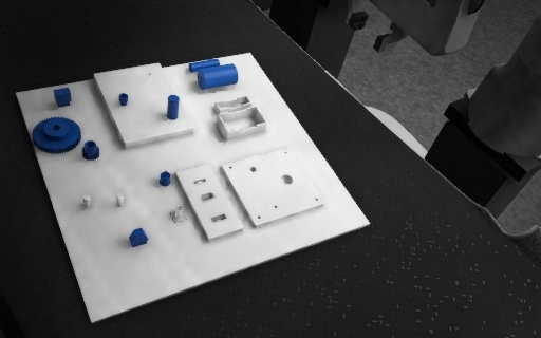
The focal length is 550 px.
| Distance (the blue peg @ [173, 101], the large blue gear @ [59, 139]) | 16 centimetres |
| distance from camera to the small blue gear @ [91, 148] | 74 centimetres |
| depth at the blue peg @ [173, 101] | 78 centimetres |
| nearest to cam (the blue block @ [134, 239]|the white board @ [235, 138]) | the blue block |
